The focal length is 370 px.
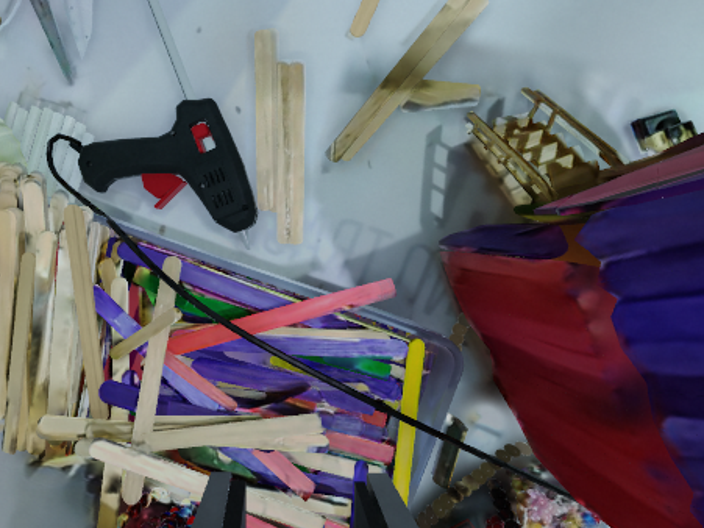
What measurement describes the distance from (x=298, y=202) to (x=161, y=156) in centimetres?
9.8

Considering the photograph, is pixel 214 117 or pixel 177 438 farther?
pixel 214 117

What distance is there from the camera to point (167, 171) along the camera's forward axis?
0.23 meters

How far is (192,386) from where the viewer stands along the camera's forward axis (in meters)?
0.18

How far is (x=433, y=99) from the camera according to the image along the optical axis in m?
0.26

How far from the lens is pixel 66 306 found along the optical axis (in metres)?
0.17

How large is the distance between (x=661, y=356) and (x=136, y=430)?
0.667ft

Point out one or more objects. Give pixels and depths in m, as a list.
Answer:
- brown bead necklace [455, 492]: 0.280 m
- wooden popsicle stick [78, 225]: 0.159 m

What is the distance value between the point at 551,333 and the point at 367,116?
164 millimetres

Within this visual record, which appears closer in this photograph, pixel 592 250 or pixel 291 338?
pixel 592 250

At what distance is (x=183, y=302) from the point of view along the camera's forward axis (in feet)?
0.61

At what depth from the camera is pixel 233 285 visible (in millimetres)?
190

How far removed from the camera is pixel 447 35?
0.854 ft

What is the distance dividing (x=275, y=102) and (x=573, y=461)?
256mm

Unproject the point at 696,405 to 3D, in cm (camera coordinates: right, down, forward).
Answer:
(7.6, 3.3, 10.9)

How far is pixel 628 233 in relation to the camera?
0.11 m

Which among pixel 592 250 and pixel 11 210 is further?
pixel 11 210

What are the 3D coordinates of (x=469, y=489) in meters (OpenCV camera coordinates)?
(0.070, 0.153, 0.280)
